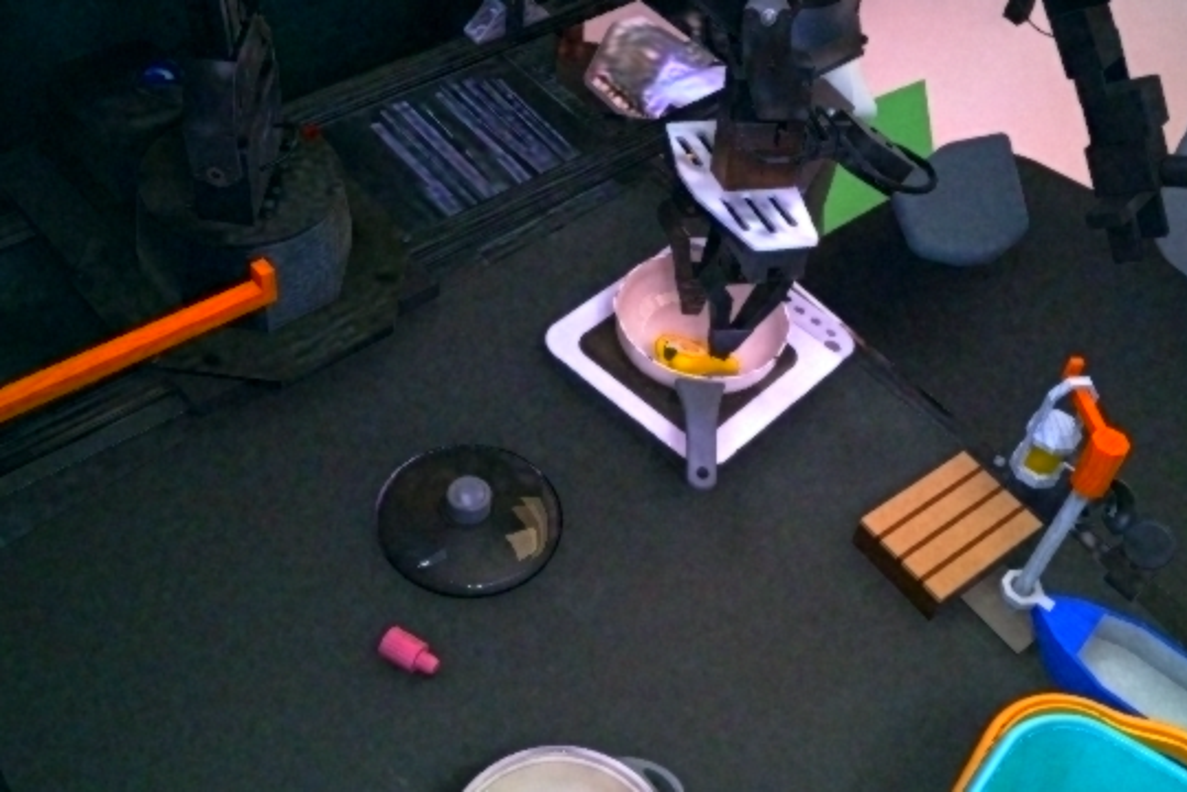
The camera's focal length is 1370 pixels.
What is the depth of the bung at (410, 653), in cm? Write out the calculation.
True size: about 3.5 cm
Opposite edges: (383, 638), (437, 669)
Size in the image = sqrt((437 - 383)^2 + (669 - 638)^2) = 62 px
Depth = focal length * true size / size in the image = 1370 * 3.5 / 62 = 77.3 cm
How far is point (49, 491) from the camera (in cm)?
81.6
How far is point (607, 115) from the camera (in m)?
1.124
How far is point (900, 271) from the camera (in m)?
1.394
